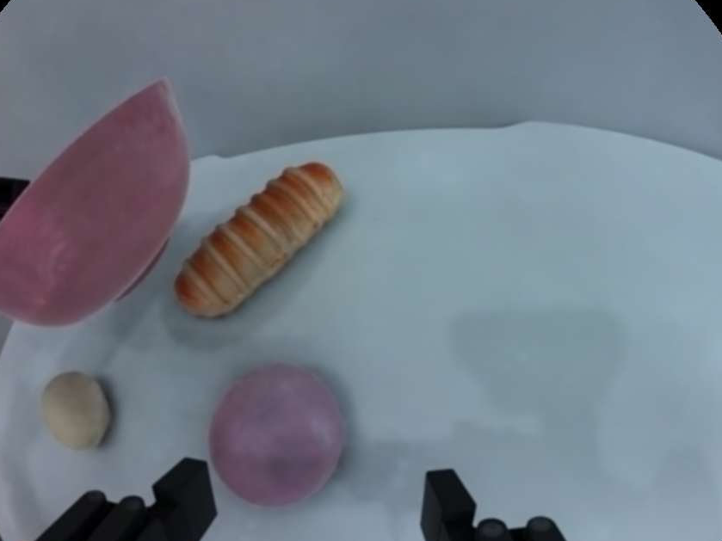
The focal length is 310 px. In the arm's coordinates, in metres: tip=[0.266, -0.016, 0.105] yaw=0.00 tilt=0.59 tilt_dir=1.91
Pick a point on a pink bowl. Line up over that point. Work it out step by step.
Pink bowl: pixel (135, 184)
Going straight down, the gripper lands at: (366, 492)
Offset right in the image ≈ -0.058 m
Offset up in the image ≈ 0.090 m
Image right, in the arm's axes = (cos(yaw), sin(yaw)) = (cos(0.00), sin(0.00)) = (1.000, 0.000)
Image up, in the arm's axes = (-sin(yaw), cos(yaw)) = (0.000, 1.000)
Move = offset right × image right + offset up × image up = -0.058 × (1.000, 0.000) + 0.090 × (0.000, 1.000) = (-0.058, 0.090) m
Goal = tip + move = (0.266, -0.016) + (-0.058, 0.090) = (0.208, 0.074) m
Length of the move = √((-0.058)² + 0.090²) = 0.107 m
Lined up already (within 0.02 m)? 0.107 ≥ 0.02, so no
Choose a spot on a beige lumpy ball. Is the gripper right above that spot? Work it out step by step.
Beige lumpy ball: pixel (77, 413)
Going straight down, the gripper lands at: (366, 492)
Offset right in the image ≈ -0.193 m
Offset up in the image ≈ 0.019 m
Image right, in the arm's axes = (cos(yaw), sin(yaw)) = (cos(0.00), sin(0.00)) = (1.000, 0.000)
Image up, in the arm's axes = (-sin(yaw), cos(yaw)) = (0.000, 1.000)
Move = offset right × image right + offset up × image up = -0.193 × (1.000, 0.000) + 0.019 × (0.000, 1.000) = (-0.193, 0.019) m
Goal = tip + move = (0.266, -0.016) + (-0.193, 0.019) = (0.073, 0.003) m
Length of the move = √((-0.193)² + 0.019²) = 0.194 m
Lined up (within 0.02 m)? 0.194 ≥ 0.02, so no
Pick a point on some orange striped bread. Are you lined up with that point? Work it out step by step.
Orange striped bread: pixel (250, 253)
Going straight down, the gripper lands at: (366, 492)
Offset right in the image ≈ -0.063 m
Offset up in the image ≈ 0.130 m
Image right, in the arm's axes = (cos(yaw), sin(yaw)) = (cos(0.00), sin(0.00)) = (1.000, 0.000)
Image up, in the arm's axes = (-sin(yaw), cos(yaw)) = (0.000, 1.000)
Move = offset right × image right + offset up × image up = -0.063 × (1.000, 0.000) + 0.130 × (0.000, 1.000) = (-0.063, 0.130) m
Goal = tip + move = (0.266, -0.016) + (-0.063, 0.130) = (0.203, 0.114) m
Length of the move = √((-0.063)² + 0.130²) = 0.144 m
Lined up (within 0.02 m)? 0.144 ≥ 0.02, so no
